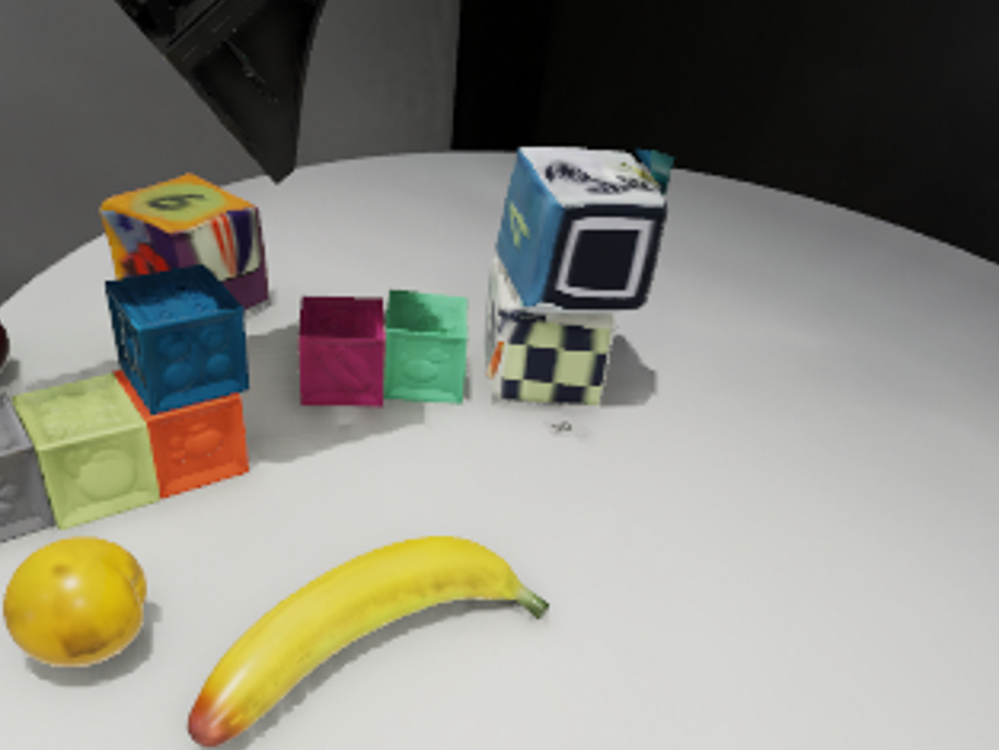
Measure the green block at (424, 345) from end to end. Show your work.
Physical size ≈ 7.5 cm
Edge pixels: (421, 401), (428, 294)
Size in pixels = √((428 - 421)² + (401 - 294)²) = 107 px
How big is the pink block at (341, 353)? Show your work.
Physical size ≈ 7.3 cm
Edge pixels: (341, 297), (341, 405)
Size in pixels = 405 - 297 = 108 px
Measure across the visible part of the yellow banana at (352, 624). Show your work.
Physical size ≈ 15.7 cm
Edge pixels: (204, 683), (507, 563)
Size in pixels = √((507 - 204)² + (683 - 563)²) = 326 px
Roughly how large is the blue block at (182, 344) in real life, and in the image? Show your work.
Physical size ≈ 7.4 cm
Edge pixels: (168, 272), (194, 405)
Size in pixels = √((194 - 168)² + (405 - 272)²) = 136 px
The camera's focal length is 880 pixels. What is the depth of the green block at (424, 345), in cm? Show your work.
Depth = focal length × physical size / size in pixels = 880 × 7.5 / 107 = 61.7 cm
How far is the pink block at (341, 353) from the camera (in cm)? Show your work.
Depth = focal length × physical size / size in pixels = 880 × 7.3 / 108 = 59.5 cm
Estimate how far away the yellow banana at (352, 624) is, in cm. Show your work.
Depth = focal length × physical size / size in pixels = 880 × 15.7 / 326 = 42.4 cm
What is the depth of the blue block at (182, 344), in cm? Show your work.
Depth = focal length × physical size / size in pixels = 880 × 7.4 / 136 = 47.9 cm
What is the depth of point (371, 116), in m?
1.494
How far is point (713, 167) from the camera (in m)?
1.377
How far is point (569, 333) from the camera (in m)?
0.574
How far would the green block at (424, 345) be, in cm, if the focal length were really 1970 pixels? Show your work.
Depth = focal length × physical size / size in pixels = 1970 × 7.5 / 107 = 138.1 cm
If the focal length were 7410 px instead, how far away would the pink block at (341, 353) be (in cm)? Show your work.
Depth = focal length × physical size / size in pixels = 7410 × 7.3 / 108 = 500.9 cm
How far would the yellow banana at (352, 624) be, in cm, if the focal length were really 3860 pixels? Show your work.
Depth = focal length × physical size / size in pixels = 3860 × 15.7 / 326 = 185.9 cm
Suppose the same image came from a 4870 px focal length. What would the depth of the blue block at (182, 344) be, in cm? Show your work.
Depth = focal length × physical size / size in pixels = 4870 × 7.4 / 136 = 265.0 cm
